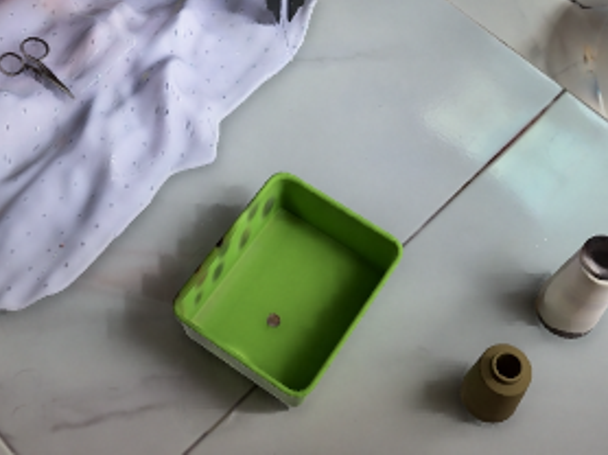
**Question:** What's the range from the camera to the small dark scissors?
[a] 1843 millimeters
[b] 861 millimeters
[c] 3943 millimeters
**Answer:** b

**Question:** How wide should I open the fingers to get around the olive thread spool?
[a] 42 millimeters
[b] 76 millimeters
**Answer:** a

**Question:** Does the green plastic basket fit in 81 millimeters of space side to side?
[a] No
[b] Yes
**Answer:** a

**Question:** Give me the direct distance from the olive thread spool at (501, 397) to the white thread cone at (580, 287).
[a] 99 millimeters
[b] 29 millimeters
[c] 53 millimeters
[d] 15 millimeters
**Answer:** a

**Question:** How far apart are the green plastic basket at (342, 265) and the small dark scissors at (47, 73) in real space, point to point?
[a] 501 millimeters
[b] 305 millimeters
**Answer:** b

